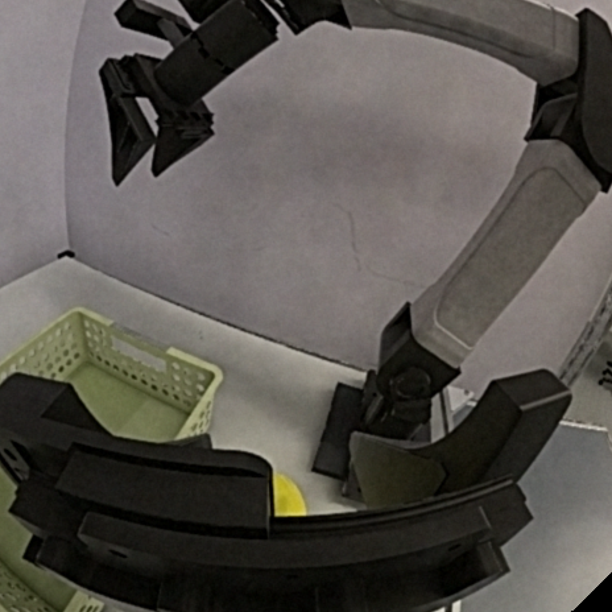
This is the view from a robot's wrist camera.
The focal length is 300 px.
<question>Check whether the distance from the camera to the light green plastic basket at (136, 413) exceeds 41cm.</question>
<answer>nope</answer>
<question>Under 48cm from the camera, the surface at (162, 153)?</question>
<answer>yep</answer>
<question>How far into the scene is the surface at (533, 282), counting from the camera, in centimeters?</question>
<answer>~37.1cm</answer>
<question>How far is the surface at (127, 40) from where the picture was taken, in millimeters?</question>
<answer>~309mm</answer>
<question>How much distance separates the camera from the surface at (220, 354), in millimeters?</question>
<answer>~418mm</answer>
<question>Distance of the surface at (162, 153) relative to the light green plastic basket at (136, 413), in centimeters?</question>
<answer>~29.6cm</answer>
